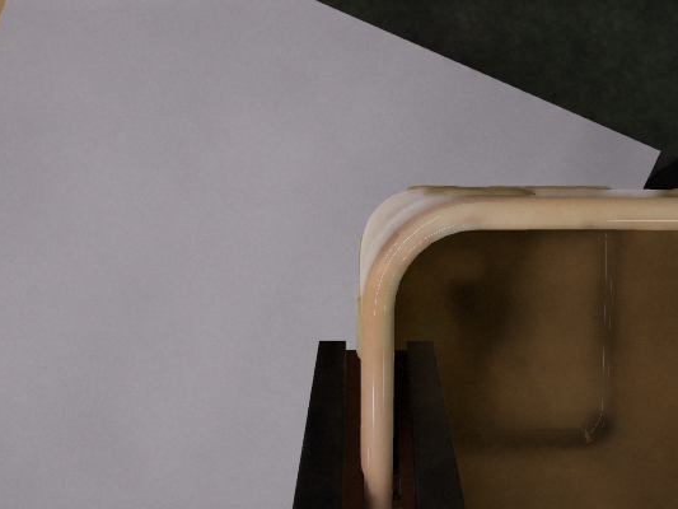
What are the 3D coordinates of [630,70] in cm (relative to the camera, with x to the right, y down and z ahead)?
(47.9, -30.2, 120.6)

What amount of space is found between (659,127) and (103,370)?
99.8 centimetres

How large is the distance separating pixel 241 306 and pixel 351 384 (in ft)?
1.533

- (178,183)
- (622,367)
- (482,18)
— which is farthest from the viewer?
(482,18)

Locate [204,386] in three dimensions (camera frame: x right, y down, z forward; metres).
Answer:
(-0.106, 0.104, 0.587)

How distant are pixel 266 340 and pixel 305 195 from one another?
0.385ft

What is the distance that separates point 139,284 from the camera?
1.902 feet

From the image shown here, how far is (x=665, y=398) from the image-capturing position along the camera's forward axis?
17.9 centimetres

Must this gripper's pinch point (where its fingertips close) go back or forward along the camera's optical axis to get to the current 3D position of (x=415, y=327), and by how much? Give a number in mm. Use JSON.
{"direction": "forward", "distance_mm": 81}

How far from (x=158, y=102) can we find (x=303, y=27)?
0.123 m

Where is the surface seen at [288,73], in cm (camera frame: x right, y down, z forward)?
(-3.8, -13.6, 55.7)

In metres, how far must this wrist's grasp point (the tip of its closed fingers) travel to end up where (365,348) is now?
0.027

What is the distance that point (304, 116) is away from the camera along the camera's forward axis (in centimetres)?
56.0

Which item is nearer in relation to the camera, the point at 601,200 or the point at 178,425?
the point at 601,200

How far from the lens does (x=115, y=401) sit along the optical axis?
1.940 ft

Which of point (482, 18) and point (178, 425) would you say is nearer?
point (178, 425)

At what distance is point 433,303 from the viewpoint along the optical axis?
0.688ft

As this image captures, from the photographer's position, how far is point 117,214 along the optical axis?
0.574 m

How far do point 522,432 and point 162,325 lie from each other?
41.6 cm

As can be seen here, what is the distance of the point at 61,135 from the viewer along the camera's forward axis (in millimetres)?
569

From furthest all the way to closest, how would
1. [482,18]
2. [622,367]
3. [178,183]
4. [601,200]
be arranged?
[482,18]
[178,183]
[622,367]
[601,200]

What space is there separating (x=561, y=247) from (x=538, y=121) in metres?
0.371

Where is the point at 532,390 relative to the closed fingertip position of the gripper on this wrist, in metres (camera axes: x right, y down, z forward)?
(0.049, 0.015, 0.083)

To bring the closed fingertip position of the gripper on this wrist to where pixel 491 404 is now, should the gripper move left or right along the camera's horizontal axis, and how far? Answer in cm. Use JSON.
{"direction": "right", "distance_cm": 3.8}

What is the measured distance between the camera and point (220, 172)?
567mm

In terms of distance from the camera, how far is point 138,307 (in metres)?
0.582

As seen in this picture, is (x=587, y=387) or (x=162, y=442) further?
(x=162, y=442)
